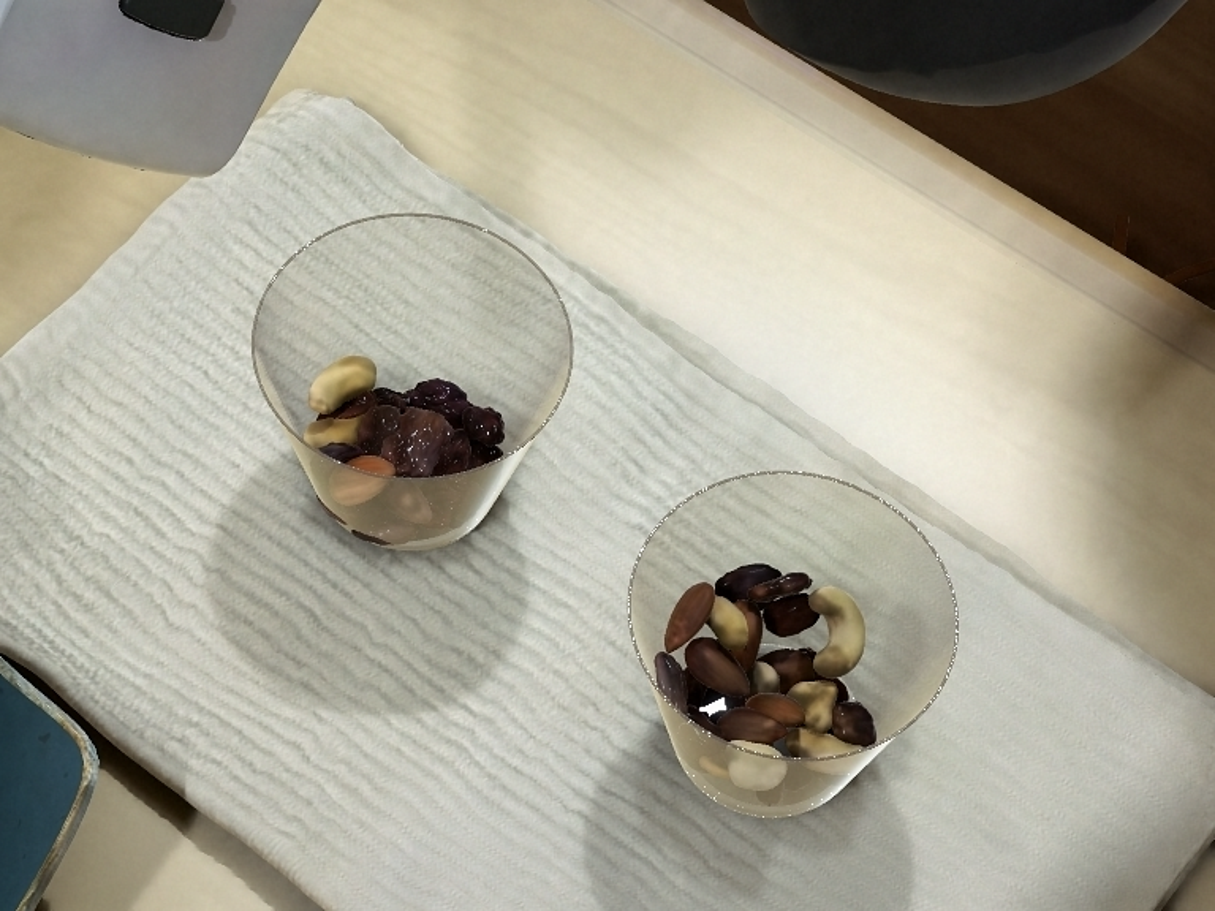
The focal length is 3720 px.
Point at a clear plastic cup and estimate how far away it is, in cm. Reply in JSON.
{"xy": [472, 334], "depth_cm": 107.6}
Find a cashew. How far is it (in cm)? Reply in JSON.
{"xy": [844, 646], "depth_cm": 102.5}
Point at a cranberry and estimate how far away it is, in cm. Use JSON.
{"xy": [424, 438], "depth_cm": 106.4}
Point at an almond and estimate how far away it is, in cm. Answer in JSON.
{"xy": [695, 603], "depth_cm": 101.8}
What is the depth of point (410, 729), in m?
1.040
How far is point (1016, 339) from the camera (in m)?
1.135
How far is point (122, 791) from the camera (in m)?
1.032
